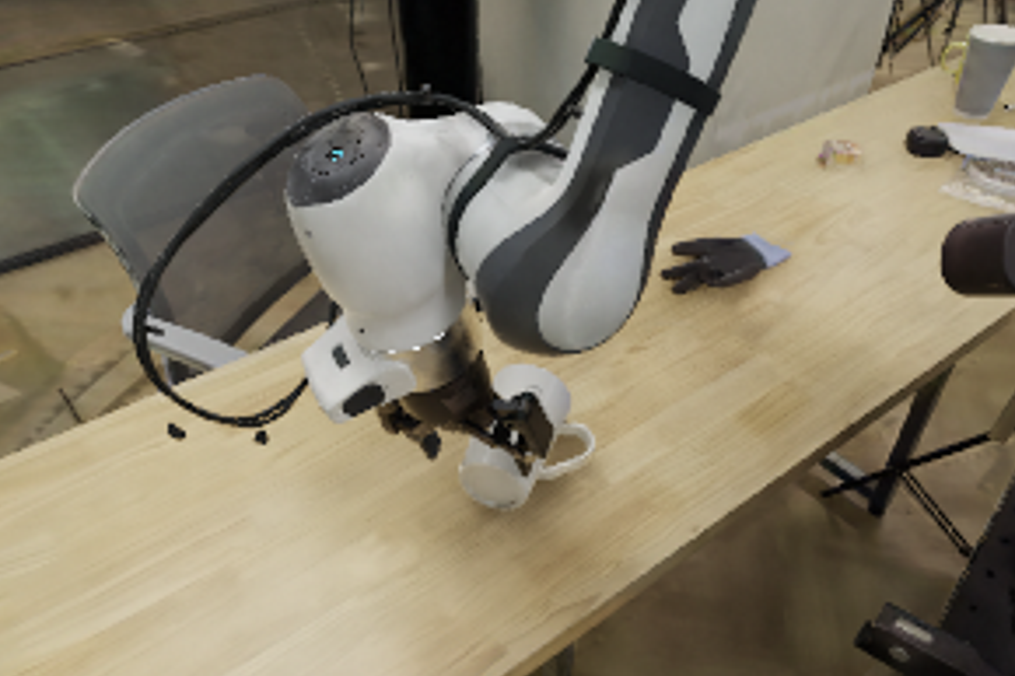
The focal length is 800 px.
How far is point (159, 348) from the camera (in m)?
1.004
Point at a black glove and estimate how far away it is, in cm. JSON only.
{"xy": [719, 271], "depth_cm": 105.1}
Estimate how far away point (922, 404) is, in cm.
141.8
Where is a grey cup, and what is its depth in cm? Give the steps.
Pixel: (978, 85)
Endpoints: (980, 118), (1001, 25)
Size in pixels = √((1001 − 980)² + (118 − 25)²) = 95 px
Real size ≈ 15.7 cm
Depth = focal length × real size ÷ size in pixels = 800 × 15.7 ÷ 95 = 132.2 cm
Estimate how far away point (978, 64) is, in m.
1.359
